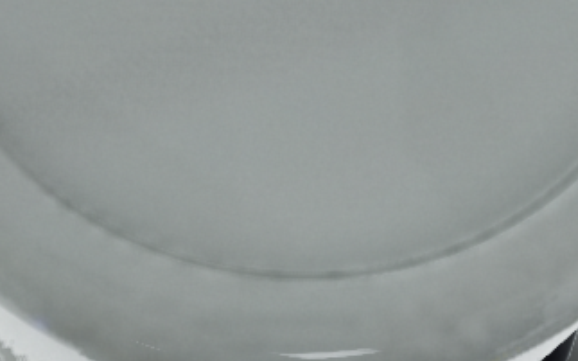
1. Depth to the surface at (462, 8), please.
Looks like 11.0 centimeters.
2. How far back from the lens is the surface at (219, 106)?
About 10.5 centimeters from the camera.
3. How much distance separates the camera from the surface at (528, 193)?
Roughly 10.4 centimeters.
